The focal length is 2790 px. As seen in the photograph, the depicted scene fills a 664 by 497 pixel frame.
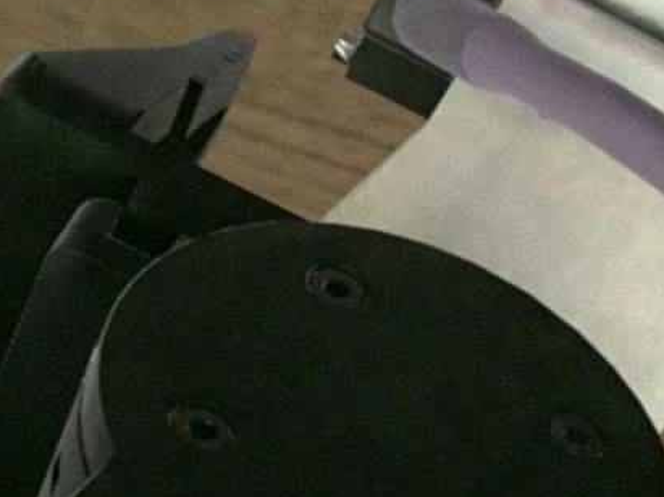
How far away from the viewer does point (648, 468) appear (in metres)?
0.26

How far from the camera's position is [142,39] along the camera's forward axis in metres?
0.72

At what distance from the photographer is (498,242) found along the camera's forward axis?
0.34 m

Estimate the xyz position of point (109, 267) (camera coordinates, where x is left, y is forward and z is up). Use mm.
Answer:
(29, 360, -2)

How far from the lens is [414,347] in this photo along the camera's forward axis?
265 millimetres

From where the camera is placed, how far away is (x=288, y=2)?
28.18 inches

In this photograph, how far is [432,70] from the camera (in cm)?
33.6

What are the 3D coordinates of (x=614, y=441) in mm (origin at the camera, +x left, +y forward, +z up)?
(-27, 264, -18)

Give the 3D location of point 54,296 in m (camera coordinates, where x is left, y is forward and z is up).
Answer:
(0.036, 0.365, -0.006)

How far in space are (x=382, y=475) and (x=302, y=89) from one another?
1.524 ft

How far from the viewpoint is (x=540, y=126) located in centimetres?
33.4

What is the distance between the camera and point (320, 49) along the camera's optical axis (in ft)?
2.34

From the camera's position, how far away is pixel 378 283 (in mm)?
270
